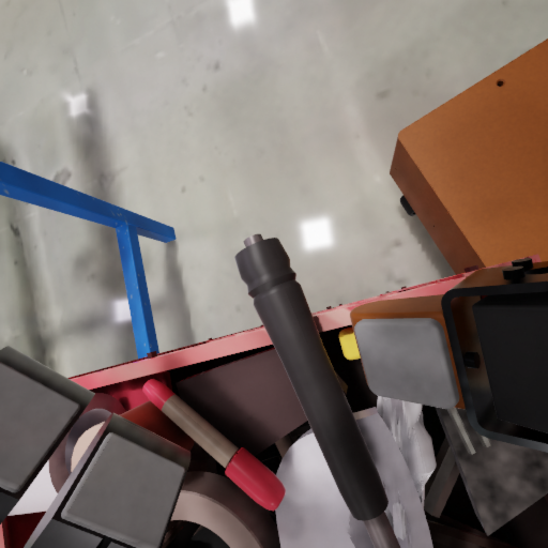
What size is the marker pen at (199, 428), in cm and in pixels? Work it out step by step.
Real span ≈ 6.5 cm
Opposite edges: (146, 382), (232, 458)
Apparent span = √((232 - 146)² + (458 - 382)²) = 115 px
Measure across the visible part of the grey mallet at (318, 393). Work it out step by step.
Real span ≈ 2.0 cm
Opposite edges: (299, 402), (340, 385)
Apparent span = √((340 - 299)² + (402 - 385)²) = 44 px
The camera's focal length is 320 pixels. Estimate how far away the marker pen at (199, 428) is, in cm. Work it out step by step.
Depth = focal length × real span / apparent span = 320 × 6.5 / 115 = 18.1 cm
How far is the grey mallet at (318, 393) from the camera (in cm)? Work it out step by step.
Depth = focal length × real span / apparent span = 320 × 2.0 / 44 = 14.5 cm
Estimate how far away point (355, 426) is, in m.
0.138
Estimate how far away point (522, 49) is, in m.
0.772
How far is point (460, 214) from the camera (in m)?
0.489
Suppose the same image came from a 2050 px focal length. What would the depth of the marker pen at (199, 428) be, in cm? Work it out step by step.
Depth = focal length × real span / apparent span = 2050 × 6.5 / 115 = 115.9 cm
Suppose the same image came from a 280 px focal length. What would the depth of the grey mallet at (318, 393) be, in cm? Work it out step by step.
Depth = focal length × real span / apparent span = 280 × 2.0 / 44 = 12.7 cm
